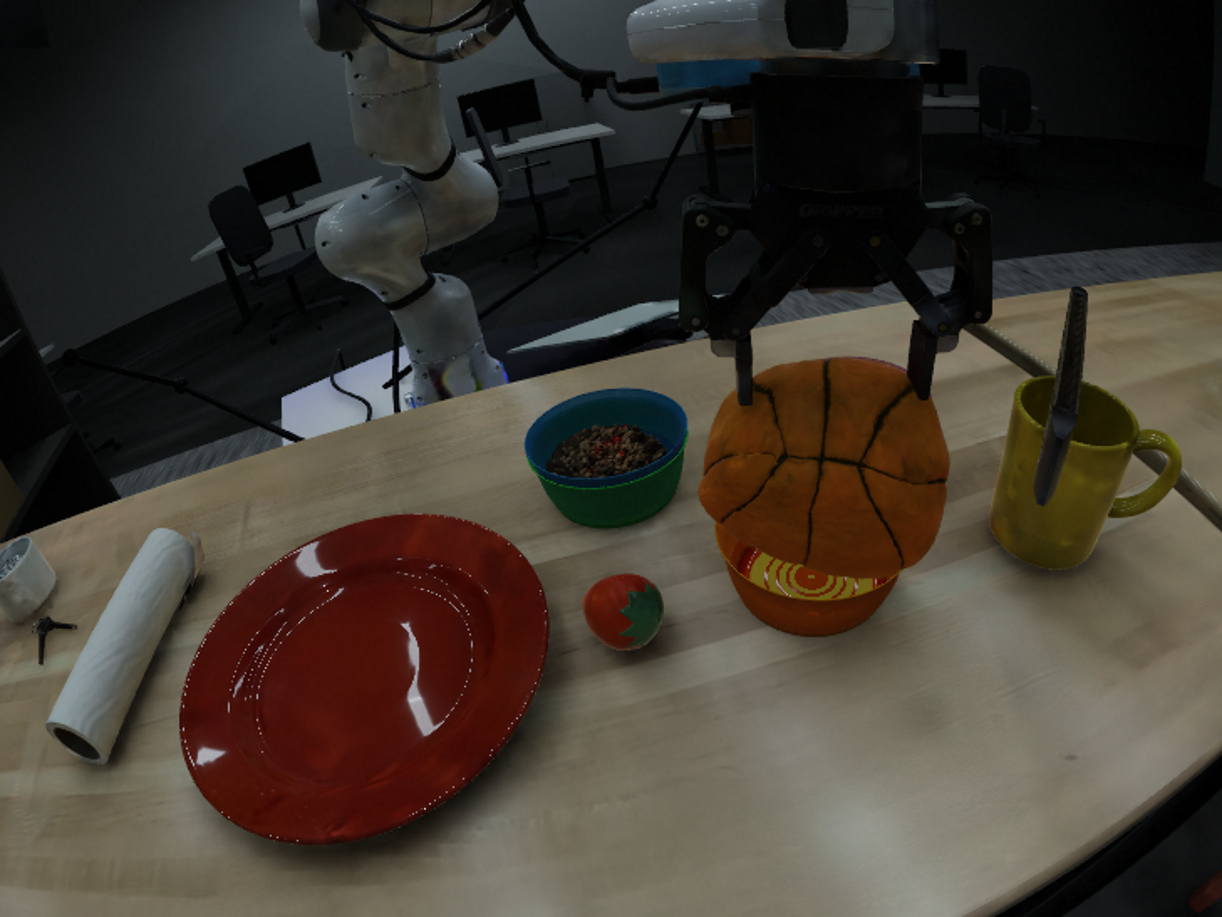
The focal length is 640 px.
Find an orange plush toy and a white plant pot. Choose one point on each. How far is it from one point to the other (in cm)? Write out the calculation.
Orange plush toy: pixel (860, 448), depth: about 28.8 cm
White plant pot: pixel (27, 582), depth: about 45.3 cm
Difference across the image: about 73.2 cm
Depth difference = 45.3 - 28.8 = 16.5 cm
Total distance = sqrt(difference across the image^2 + depth difference^2) = sqrt(73.2^2 + 16.5^2) = 75.0 cm
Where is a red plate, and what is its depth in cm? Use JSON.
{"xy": [371, 661], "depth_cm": 37.8}
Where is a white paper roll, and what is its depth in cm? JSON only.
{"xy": [166, 579], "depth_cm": 42.6}
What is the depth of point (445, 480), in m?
0.539
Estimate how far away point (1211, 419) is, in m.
0.444
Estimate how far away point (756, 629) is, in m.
0.368
